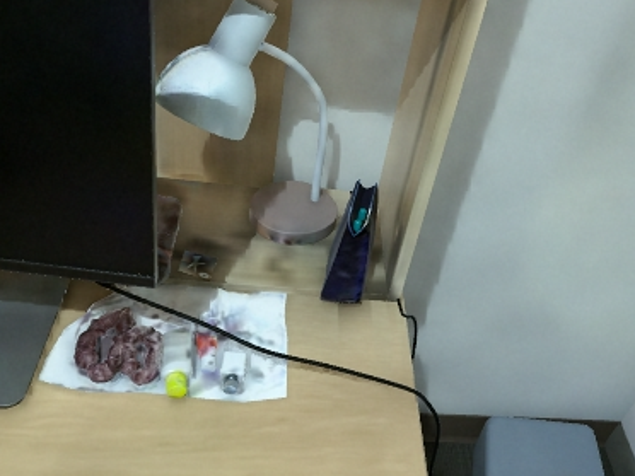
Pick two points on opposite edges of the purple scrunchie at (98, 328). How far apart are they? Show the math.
Physical size ≈ 5.3 cm
Edges: (79, 334), (120, 348)
Apparent size = √((120 - 79)² + (348 - 334)²) = 43 px
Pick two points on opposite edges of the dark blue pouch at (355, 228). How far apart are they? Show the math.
Physical size ≈ 16.8 cm
Edges: (340, 301), (364, 187)
Apparent size = √((364 - 340)² + (301 - 187)²) = 116 px
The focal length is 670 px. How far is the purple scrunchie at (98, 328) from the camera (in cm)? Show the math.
Depth = focal length · physical size / apparent size = 670 · 5.3 / 43 = 82.6 cm
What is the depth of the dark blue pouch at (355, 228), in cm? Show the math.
Depth = focal length · physical size / apparent size = 670 · 16.8 / 116 = 97.0 cm
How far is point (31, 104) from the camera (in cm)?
56.3
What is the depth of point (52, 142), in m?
0.59
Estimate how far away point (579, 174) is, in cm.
117.7
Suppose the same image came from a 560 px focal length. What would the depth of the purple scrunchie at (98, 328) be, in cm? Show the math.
Depth = focal length · physical size / apparent size = 560 · 5.3 / 43 = 69.0 cm
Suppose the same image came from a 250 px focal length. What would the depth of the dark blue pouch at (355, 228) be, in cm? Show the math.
Depth = focal length · physical size / apparent size = 250 · 16.8 / 116 = 36.2 cm
